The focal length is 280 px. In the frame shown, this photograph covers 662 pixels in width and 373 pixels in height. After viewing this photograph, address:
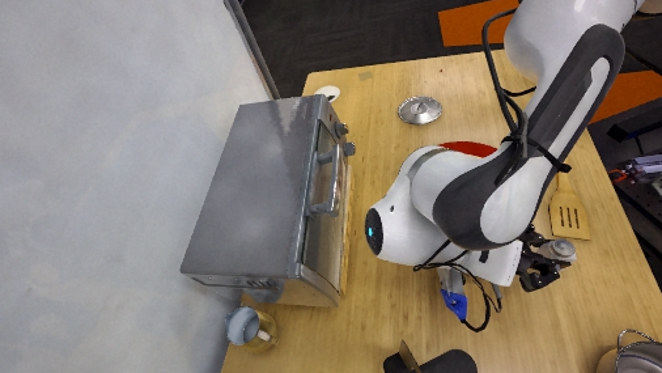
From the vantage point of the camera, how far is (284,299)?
486mm

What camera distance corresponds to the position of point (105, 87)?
388 mm

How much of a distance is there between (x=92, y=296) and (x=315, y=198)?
34.2cm

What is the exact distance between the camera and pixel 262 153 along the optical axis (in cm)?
52.1

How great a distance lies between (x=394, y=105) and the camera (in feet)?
2.951

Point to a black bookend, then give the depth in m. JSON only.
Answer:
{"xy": [450, 371], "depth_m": 0.482}

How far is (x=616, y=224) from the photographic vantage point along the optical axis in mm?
586

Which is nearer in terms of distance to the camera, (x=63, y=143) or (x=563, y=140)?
(x=563, y=140)

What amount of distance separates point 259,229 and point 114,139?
0.823 ft

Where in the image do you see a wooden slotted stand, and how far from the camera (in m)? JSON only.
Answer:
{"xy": [347, 203], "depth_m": 0.640}

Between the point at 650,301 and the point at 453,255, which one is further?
the point at 650,301

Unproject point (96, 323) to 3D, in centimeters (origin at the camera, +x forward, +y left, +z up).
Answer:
(34.9, 32.1, -18.7)

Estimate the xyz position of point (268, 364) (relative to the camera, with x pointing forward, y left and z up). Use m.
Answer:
(0.528, 0.125, -0.351)

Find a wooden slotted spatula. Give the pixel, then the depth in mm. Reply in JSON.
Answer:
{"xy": [565, 203], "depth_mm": 620}

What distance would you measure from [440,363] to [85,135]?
0.652 meters

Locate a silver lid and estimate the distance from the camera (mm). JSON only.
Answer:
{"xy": [425, 105], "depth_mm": 861}

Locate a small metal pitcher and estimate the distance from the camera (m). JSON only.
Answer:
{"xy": [253, 327], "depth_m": 0.573}

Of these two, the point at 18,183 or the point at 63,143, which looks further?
the point at 63,143

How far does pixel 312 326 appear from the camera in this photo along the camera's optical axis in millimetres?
558

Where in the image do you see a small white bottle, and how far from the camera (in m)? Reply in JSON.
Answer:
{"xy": [568, 254], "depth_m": 0.487}

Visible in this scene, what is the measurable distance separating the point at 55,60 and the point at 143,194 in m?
0.201

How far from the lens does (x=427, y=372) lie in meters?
0.485

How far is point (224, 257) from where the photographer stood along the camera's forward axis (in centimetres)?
40.8
